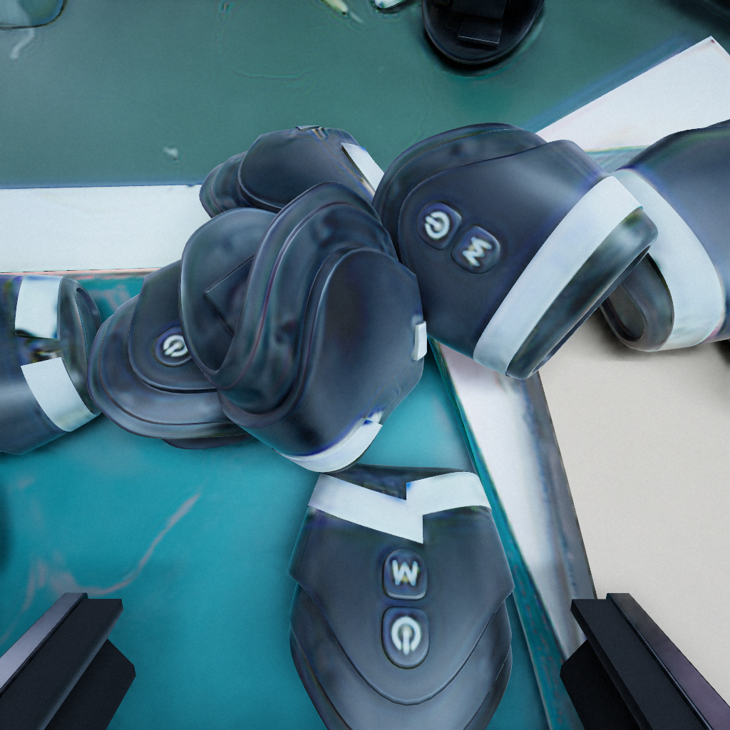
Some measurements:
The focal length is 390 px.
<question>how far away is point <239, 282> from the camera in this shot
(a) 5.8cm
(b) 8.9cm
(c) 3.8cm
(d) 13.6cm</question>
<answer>(b)</answer>
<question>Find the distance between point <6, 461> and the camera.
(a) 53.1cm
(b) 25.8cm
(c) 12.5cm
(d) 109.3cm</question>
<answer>(c)</answer>
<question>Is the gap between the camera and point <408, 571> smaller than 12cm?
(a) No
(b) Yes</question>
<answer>(b)</answer>
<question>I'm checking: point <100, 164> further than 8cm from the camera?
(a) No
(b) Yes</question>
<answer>(b)</answer>
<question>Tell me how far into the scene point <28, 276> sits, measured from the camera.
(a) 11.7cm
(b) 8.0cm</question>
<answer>(a)</answer>
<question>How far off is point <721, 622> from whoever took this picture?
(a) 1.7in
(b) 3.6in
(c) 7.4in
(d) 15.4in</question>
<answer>(b)</answer>
